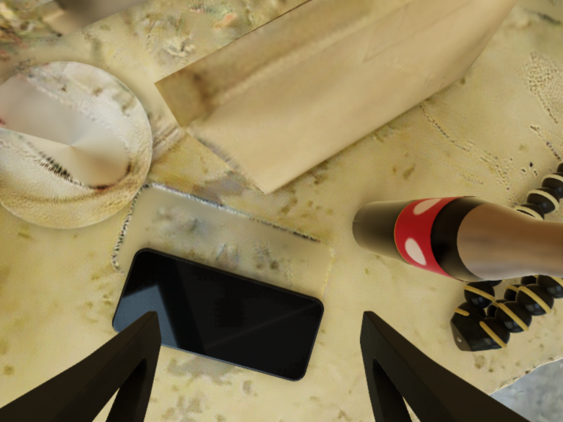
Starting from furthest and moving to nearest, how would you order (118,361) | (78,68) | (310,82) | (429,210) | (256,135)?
1. (78,68)
2. (429,210)
3. (256,135)
4. (310,82)
5. (118,361)

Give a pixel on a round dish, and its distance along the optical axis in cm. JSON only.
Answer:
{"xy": [61, 165], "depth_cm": 30.8}

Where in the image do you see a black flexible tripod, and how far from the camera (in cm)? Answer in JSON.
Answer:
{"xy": [495, 322], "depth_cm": 32.6}

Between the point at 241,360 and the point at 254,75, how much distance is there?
0.851 feet

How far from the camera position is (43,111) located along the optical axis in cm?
30.5

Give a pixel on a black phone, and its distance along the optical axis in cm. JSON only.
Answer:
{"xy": [284, 345], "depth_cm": 33.5}

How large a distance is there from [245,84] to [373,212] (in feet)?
0.620

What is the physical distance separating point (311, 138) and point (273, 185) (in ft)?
0.238

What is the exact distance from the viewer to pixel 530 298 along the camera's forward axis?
0.316m

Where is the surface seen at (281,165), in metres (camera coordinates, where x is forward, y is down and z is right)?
(0.281, -0.036, 0.000)

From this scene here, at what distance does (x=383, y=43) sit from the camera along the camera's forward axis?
193mm

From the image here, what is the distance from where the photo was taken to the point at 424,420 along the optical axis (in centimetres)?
8.1

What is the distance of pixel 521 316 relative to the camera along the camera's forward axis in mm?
316

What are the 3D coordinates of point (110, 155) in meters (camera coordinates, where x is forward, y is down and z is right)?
(0.314, -0.050, -0.153)

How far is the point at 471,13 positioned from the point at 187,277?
0.949ft

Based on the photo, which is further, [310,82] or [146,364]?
[310,82]

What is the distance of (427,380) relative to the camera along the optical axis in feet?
0.269

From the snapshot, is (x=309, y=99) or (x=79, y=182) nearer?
(x=309, y=99)

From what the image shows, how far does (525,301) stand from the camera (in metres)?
0.318

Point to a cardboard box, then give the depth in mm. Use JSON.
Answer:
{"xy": [301, 89], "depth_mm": 186}

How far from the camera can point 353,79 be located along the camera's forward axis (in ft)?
0.696
